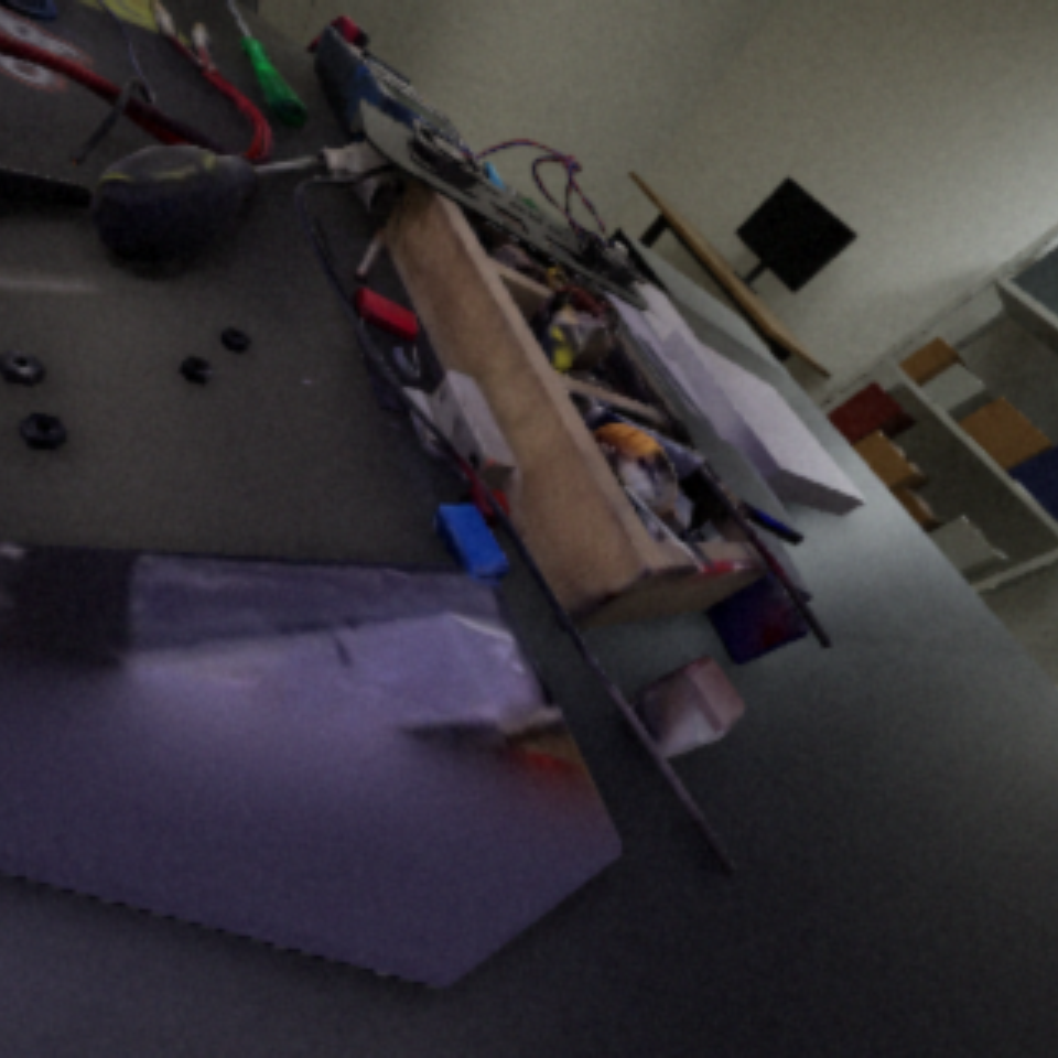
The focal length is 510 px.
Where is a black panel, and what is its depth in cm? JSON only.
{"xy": [391, 137], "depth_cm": 27.1}
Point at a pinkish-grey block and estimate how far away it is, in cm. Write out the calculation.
Pixel: (679, 725)
Edges: (648, 735), (729, 681)
Apparent span = sqrt((729 - 648)**2 + (735 - 681)**2) = 97 px
Actual span ~ 3.5 cm
Distance = focal length * actual span / apparent span = 510 * 3.5 / 97 = 18.4 cm
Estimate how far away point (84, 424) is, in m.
0.13
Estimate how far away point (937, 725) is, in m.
0.37
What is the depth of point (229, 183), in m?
0.20
